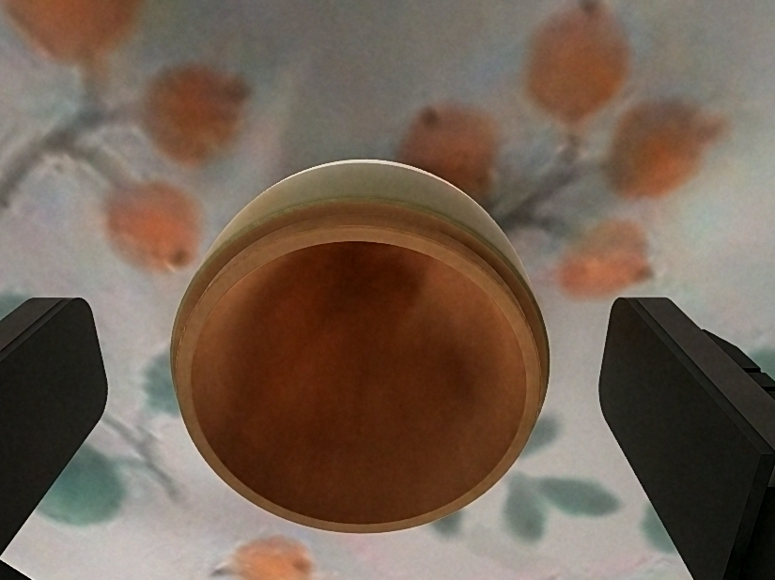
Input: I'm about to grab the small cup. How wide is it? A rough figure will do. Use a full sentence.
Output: The true width of the small cup is 5 centimetres.
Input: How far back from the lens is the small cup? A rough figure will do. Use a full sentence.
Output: From the lens, the small cup is about 12 centimetres away.
